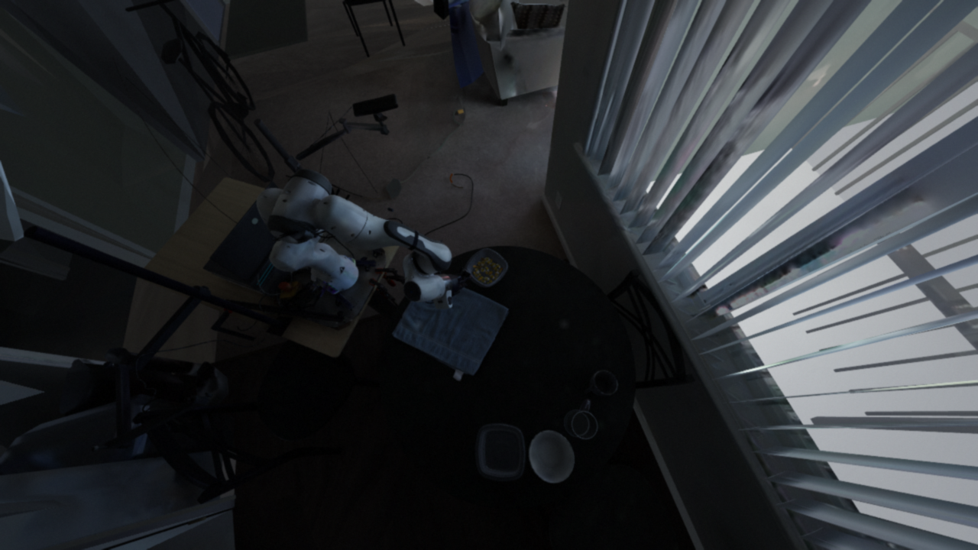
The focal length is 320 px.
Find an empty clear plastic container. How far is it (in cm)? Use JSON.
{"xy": [501, 462], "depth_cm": 118.3}
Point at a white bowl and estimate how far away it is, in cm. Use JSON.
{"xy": [545, 448], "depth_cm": 118.5}
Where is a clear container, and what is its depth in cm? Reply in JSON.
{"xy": [494, 255], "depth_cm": 148.5}
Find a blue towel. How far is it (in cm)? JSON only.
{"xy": [461, 347], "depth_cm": 136.0}
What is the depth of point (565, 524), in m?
1.322
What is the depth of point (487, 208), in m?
2.556
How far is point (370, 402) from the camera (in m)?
2.012
